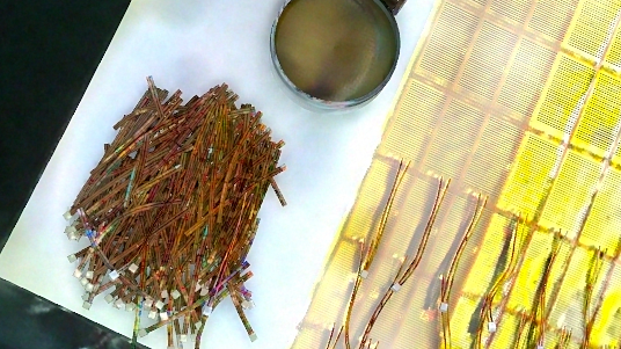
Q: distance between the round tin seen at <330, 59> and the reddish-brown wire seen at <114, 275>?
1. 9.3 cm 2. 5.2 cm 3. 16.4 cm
3
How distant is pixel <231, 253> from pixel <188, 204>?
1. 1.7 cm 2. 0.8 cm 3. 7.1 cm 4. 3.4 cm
4
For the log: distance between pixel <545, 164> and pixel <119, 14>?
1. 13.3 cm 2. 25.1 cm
2
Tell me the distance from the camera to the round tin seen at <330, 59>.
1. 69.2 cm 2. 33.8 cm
1
